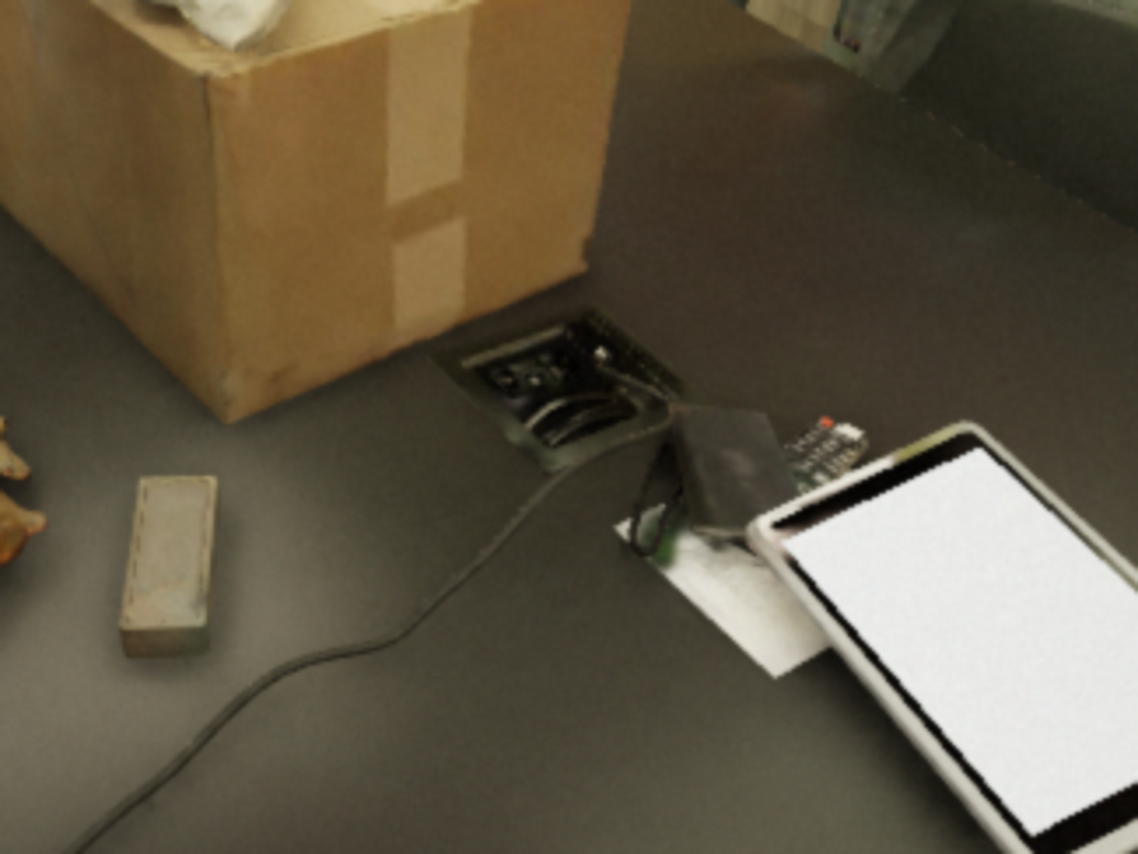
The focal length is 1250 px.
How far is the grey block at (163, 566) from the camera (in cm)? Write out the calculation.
Physical size: about 5.3 cm
Opposite edges: (126, 563), (212, 570)
Size in the image = sqrt((212 - 126)^2 + (570 - 563)^2) = 86 px
Distance = focal length * physical size / size in the image = 1250 * 5.3 / 86 = 77.0 cm
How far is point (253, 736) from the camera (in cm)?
71.5
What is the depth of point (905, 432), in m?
0.941
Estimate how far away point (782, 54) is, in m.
1.392
